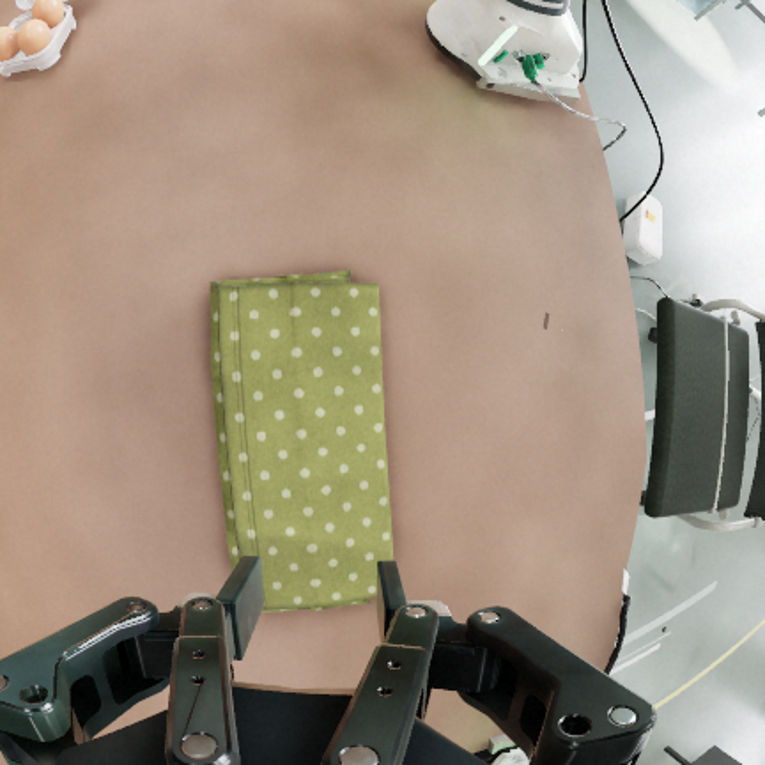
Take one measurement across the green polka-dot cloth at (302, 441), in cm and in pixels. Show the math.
True size ≈ 15.5 cm
Edges: (218, 446), (385, 437)
Size in the image = √((385 - 218)² + (446 - 437)²) = 167 px
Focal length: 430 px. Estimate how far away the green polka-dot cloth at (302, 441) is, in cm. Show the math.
Depth = focal length × true size / size in the image = 430 × 15.5 / 167 = 39.9 cm
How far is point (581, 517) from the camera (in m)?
0.46
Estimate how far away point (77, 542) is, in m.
0.35
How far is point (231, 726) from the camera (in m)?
0.06
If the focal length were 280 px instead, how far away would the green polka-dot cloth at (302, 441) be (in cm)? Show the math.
Depth = focal length × true size / size in the image = 280 × 15.5 / 167 = 26.0 cm
